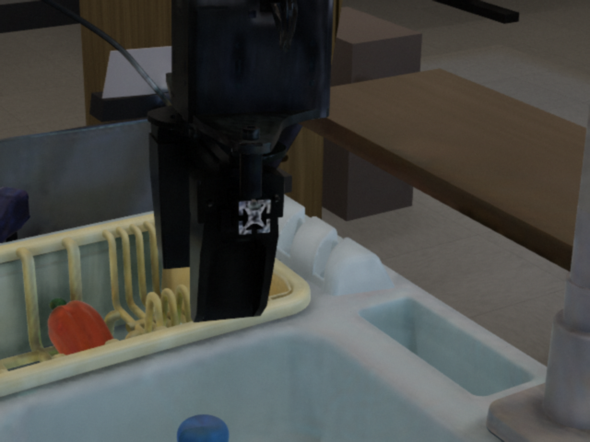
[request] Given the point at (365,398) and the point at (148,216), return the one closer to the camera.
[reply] point at (365,398)
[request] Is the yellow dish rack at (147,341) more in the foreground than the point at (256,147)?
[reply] no
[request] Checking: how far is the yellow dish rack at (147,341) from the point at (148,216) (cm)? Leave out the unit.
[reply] 14.0
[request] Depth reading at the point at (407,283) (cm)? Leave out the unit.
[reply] 61.6
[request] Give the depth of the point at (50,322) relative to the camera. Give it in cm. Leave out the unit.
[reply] 61.9
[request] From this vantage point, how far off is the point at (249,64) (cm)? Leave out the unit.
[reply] 37.8
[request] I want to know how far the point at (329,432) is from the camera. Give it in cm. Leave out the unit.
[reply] 57.5
